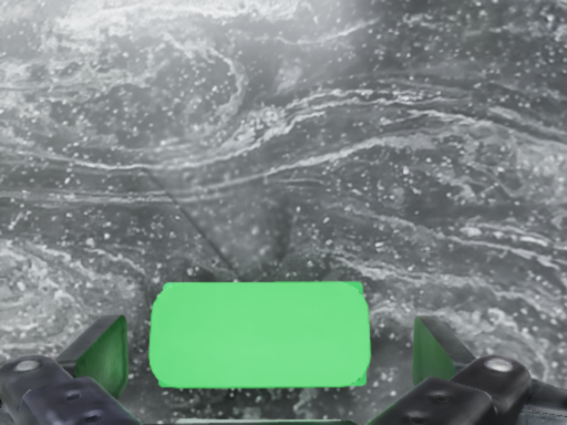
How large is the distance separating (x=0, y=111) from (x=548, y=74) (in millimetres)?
212

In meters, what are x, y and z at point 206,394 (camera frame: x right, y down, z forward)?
(-0.026, 0.061, 0.167)

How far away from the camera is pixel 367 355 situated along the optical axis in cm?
13.4

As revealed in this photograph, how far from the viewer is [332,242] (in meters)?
0.18

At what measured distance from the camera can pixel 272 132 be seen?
0.19m

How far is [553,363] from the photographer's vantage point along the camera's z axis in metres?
0.17

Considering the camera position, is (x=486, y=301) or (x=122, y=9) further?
(x=122, y=9)

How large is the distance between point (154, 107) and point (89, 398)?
0.431 feet

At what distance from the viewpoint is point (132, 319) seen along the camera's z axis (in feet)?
0.57

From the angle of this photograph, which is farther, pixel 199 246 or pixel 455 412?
pixel 199 246

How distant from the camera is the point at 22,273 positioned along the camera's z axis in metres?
0.18

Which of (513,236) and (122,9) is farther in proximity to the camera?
(122,9)

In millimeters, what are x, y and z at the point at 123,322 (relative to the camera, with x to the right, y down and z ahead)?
(-47, 33, 148)

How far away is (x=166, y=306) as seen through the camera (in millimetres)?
136

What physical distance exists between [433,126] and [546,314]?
0.256 ft

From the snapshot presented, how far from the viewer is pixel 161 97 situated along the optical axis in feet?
0.63
